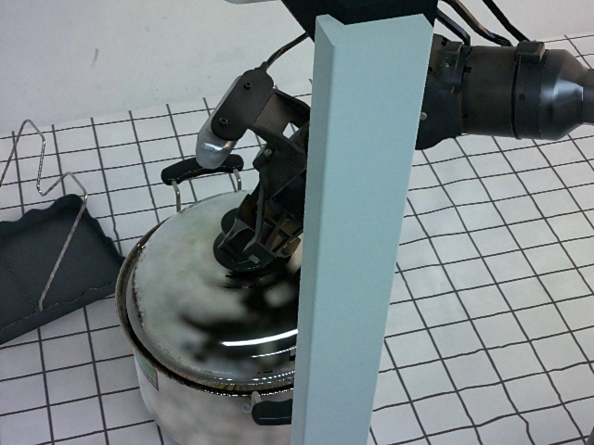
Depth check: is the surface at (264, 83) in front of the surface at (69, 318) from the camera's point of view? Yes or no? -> yes
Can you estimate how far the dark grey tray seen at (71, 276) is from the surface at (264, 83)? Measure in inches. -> 15.7 inches
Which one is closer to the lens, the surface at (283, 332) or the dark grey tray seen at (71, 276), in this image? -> the surface at (283, 332)
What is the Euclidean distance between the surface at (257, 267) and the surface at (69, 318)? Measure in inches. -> 10.9 inches
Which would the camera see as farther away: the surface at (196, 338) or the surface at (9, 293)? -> the surface at (9, 293)
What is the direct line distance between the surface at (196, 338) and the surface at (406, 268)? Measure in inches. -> 13.6 inches
